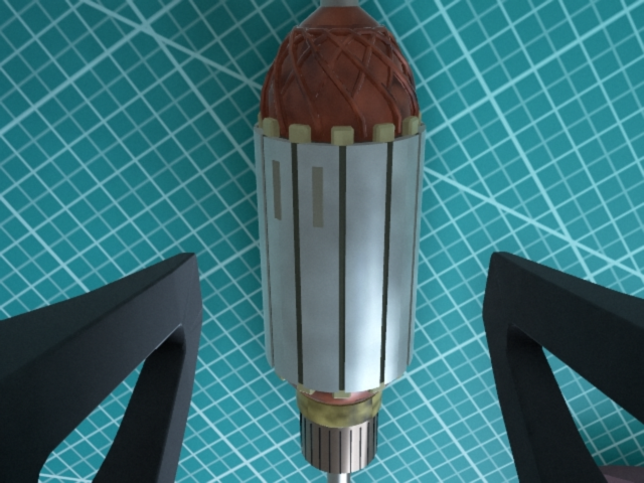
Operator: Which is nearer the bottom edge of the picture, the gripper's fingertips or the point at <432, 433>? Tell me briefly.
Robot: The point at <432, 433> is nearer the bottom of the picture than the gripper's fingertips.
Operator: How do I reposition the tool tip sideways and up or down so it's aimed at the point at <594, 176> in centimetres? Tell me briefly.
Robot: About 5.5 cm to the right and 0.9 cm up.
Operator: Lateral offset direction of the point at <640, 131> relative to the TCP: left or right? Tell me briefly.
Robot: Right, no doubt.
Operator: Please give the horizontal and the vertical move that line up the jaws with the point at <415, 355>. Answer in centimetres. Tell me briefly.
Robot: 1.9 cm to the right and 3.6 cm down.
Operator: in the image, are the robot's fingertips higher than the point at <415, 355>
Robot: Yes.
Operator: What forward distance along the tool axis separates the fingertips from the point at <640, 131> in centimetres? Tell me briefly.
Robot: 2.8 cm more.
